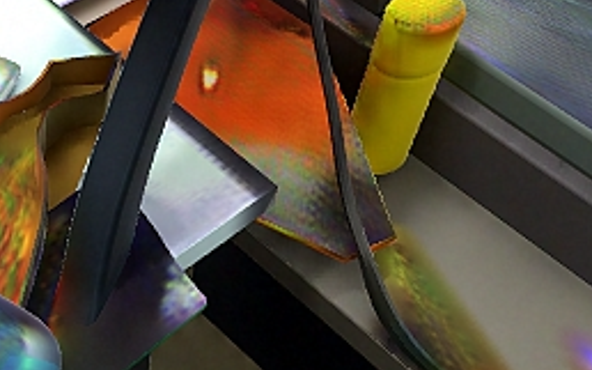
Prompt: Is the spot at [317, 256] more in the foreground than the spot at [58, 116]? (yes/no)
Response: no

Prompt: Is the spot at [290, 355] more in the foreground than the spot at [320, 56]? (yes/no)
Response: no

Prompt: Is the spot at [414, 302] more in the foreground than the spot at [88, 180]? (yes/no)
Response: no

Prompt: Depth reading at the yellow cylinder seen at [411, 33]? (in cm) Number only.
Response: 89.7

